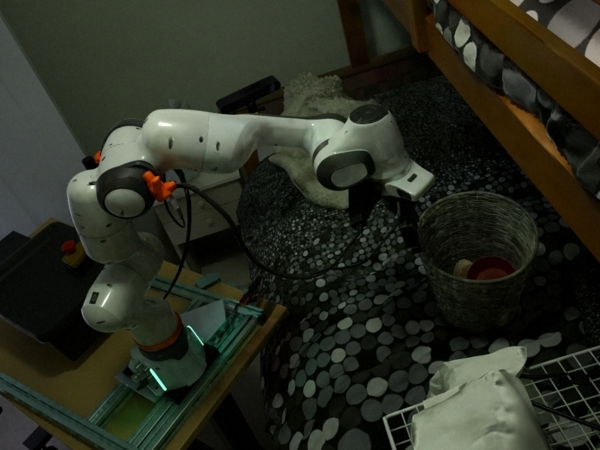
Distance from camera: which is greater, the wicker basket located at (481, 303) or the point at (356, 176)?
wicker basket located at (481, 303)
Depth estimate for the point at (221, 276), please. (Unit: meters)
2.88
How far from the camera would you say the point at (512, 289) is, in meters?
1.32
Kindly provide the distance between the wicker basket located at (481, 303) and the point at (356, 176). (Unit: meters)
0.48
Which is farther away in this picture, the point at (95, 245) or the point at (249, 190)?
point at (249, 190)
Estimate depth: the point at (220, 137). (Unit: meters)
1.03
